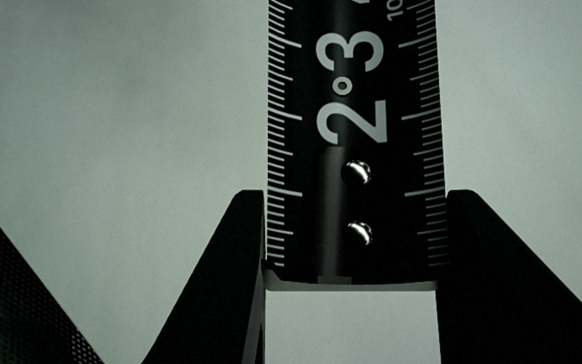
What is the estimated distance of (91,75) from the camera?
14.83 inches

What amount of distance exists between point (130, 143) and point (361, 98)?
0.283m

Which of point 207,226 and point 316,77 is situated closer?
point 316,77

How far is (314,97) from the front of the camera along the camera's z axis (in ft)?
0.319

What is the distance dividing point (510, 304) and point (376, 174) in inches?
1.25

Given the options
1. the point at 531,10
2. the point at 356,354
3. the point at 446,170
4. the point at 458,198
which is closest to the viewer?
the point at 458,198

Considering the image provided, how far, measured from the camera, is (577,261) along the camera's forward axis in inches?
13.86

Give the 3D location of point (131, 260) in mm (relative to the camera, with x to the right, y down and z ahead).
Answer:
(-75, 37, 351)

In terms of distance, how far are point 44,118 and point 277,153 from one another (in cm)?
30.5

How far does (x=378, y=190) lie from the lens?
0.308ft

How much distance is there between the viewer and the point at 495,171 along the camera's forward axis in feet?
1.193

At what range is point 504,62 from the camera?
0.379m

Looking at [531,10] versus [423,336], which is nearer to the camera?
[423,336]

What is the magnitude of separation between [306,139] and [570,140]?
30.5cm

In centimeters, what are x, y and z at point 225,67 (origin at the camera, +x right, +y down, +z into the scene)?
(-3.3, -5.8, 37.8)

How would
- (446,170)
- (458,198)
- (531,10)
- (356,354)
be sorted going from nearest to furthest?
(458,198)
(356,354)
(446,170)
(531,10)

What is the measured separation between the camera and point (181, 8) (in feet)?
1.269

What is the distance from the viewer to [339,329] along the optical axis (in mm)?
343

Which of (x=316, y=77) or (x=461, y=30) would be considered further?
(x=461, y=30)

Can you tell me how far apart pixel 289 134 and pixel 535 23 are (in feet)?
1.070

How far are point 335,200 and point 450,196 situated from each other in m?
0.014

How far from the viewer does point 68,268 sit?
35.0 cm

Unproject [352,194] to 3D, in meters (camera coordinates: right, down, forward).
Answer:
(0.008, 0.002, 0.094)
